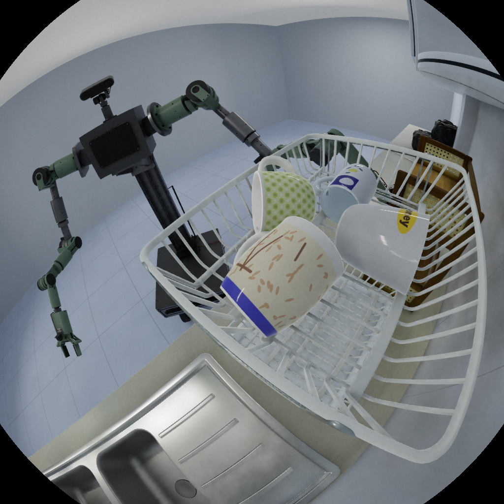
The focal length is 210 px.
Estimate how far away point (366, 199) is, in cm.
24.7
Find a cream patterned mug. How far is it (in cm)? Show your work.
Pixel: (294, 263)
Edges: (241, 312), (322, 231)
Span in pixels = √((322 − 241)² + (312 − 231)²) = 115 px
Real span ≈ 9.1 cm
Distance = focal length × real span ÷ span in pixels = 210 × 9.1 ÷ 115 = 16.6 cm
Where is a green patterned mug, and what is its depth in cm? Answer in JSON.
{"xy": [274, 188], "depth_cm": 22.4}
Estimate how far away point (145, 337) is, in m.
1.485
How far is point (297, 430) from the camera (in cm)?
35.9
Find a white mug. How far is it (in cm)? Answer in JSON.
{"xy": [368, 229], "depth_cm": 17.6}
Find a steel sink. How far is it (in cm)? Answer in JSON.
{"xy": [273, 471], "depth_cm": 29.7}
